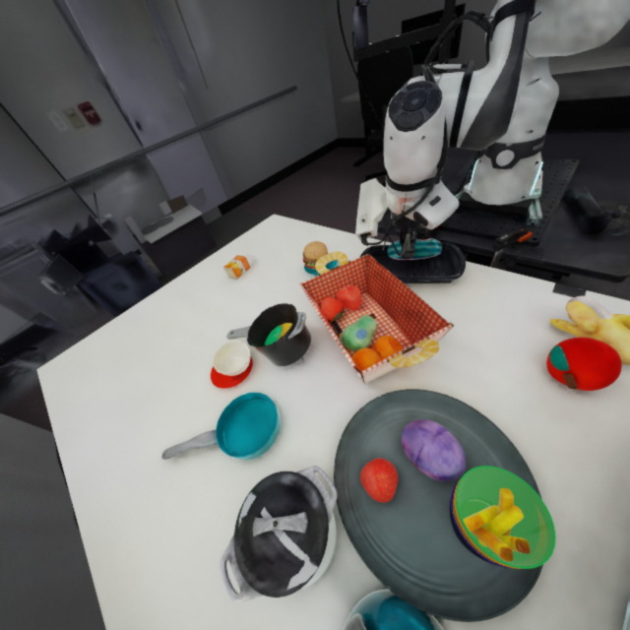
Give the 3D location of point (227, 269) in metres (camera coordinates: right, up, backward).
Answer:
(-0.266, 0.140, -0.798)

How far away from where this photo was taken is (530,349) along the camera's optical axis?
0.47 m

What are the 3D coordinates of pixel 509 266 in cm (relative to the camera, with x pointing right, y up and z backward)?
(51.2, 12.8, -68.7)

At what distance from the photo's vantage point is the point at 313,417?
46.9 cm

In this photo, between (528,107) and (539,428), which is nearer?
(539,428)

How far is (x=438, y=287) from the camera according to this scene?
2.051ft

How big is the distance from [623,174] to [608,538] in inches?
36.66

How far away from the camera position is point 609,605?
0.889 feet

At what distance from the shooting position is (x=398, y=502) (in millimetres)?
358

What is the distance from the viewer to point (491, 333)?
0.51 meters

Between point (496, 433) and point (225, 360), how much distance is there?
1.656ft

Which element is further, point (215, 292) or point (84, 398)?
point (215, 292)

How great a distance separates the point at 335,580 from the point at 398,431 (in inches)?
7.98

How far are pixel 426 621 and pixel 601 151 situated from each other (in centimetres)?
127.4

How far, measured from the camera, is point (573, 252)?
58.9 cm

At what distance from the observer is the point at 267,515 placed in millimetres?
307

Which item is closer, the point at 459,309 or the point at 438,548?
the point at 438,548
